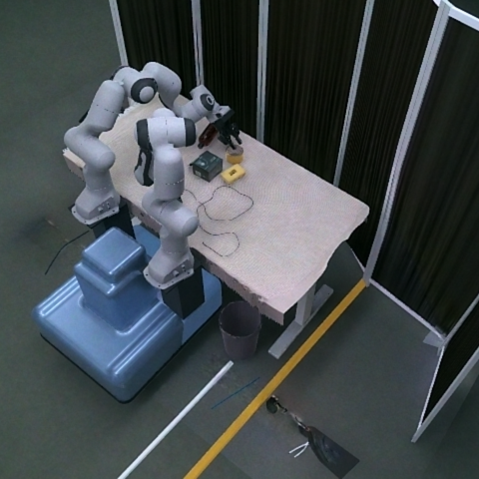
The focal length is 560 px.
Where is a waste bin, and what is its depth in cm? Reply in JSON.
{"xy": [242, 340], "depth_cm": 272.9}
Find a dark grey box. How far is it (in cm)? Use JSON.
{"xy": [210, 169], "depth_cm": 268.7}
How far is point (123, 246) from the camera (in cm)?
242.8
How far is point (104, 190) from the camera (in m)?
2.484
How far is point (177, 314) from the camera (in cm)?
265.2
